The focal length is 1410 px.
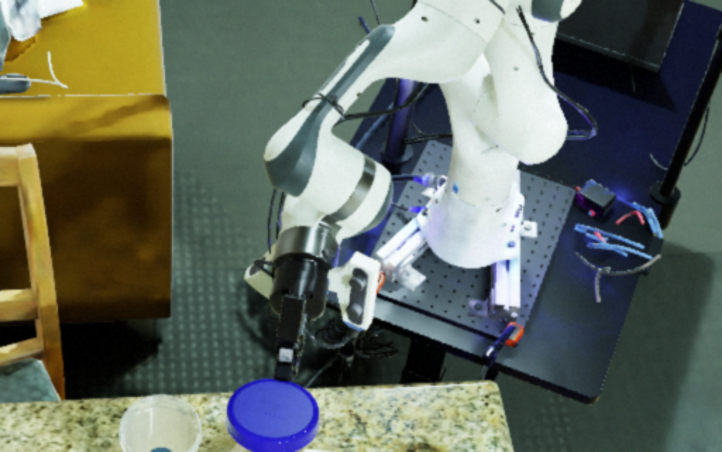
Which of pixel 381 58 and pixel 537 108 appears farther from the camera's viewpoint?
pixel 537 108

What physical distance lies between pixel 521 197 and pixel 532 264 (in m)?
0.125

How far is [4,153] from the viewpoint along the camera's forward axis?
2.195m

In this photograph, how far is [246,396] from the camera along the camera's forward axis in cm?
174.2

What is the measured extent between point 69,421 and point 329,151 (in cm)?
53.7

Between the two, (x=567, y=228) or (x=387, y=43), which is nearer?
(x=387, y=43)

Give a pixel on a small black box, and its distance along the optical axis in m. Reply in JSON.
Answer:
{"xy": [585, 195], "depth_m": 2.649}

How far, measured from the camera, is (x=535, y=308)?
2.492 m

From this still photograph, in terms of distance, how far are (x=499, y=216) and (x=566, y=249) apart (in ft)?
0.835

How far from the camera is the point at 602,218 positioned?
8.722 feet

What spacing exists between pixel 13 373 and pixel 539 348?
0.905 meters

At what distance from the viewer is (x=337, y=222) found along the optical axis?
189.6 centimetres

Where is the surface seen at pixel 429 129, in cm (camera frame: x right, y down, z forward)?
(13.4, -19.0, 276.7)

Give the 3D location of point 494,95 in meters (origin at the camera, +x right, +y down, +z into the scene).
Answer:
(0.205, -0.201, 2.167)

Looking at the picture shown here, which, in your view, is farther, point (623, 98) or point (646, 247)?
point (623, 98)

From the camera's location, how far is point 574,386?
2.388m

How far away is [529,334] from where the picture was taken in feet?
8.046

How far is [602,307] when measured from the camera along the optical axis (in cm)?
251.2
